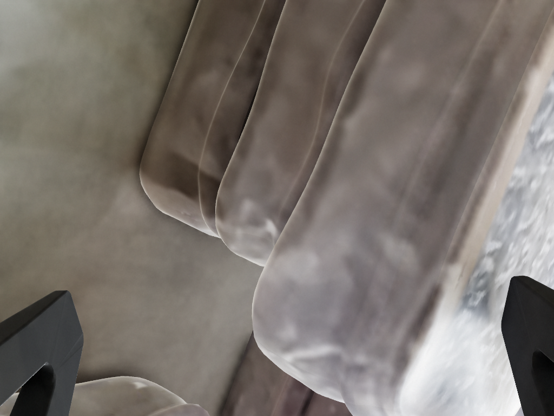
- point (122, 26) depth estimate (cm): 16.1
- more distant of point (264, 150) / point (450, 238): point (264, 150)
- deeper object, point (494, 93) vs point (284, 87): point (284, 87)
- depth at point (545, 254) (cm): 13.3
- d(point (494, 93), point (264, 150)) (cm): 6.5
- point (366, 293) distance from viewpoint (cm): 10.2
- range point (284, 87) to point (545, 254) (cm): 7.7
